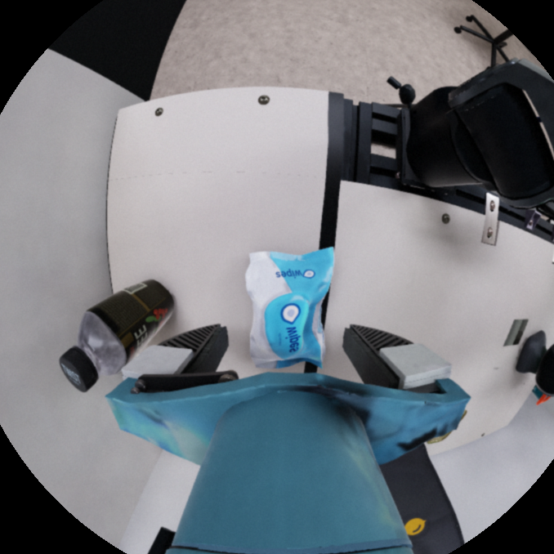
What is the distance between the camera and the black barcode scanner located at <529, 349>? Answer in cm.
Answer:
23.6 cm
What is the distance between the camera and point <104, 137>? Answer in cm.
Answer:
20.6 cm
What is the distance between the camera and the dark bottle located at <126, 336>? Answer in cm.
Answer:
17.3 cm
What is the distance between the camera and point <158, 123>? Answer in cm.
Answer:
21.3 cm
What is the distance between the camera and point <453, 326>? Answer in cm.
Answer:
26.0 cm
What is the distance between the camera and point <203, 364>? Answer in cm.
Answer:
12.0 cm
